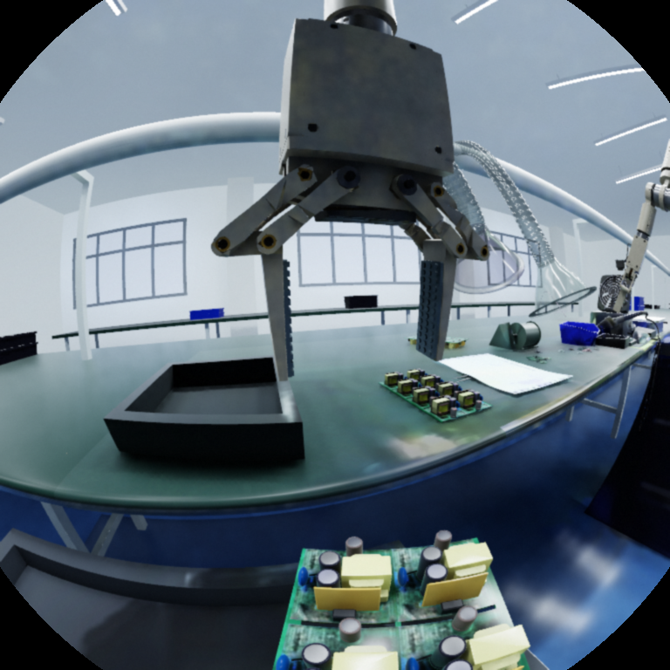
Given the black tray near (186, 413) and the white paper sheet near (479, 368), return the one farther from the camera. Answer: the white paper sheet
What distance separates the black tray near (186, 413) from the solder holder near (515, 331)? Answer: approximately 66.6 centimetres
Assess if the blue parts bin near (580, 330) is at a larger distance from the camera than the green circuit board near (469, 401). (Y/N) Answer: Y
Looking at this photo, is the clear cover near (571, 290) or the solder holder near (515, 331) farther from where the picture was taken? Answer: the solder holder
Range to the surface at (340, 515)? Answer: approximately 97.0 centimetres
